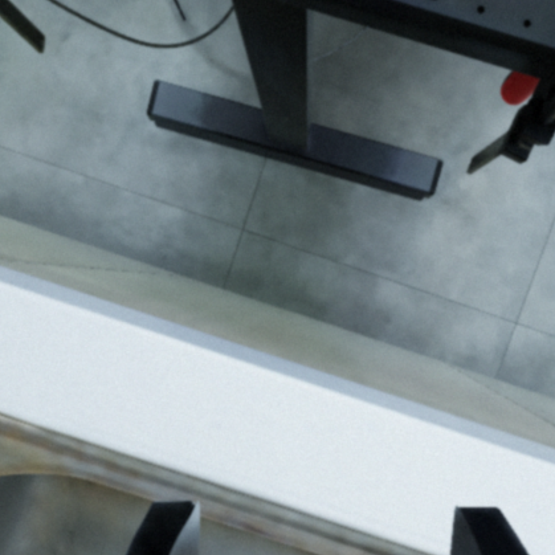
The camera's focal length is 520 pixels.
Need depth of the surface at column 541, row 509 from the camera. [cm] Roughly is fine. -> 21
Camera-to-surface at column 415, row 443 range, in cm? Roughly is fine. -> 22
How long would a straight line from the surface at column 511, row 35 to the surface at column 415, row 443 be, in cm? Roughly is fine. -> 26
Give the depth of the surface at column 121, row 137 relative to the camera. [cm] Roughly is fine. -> 111
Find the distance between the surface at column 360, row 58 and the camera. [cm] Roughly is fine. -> 107
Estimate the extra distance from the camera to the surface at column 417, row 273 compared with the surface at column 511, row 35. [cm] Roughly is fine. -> 73
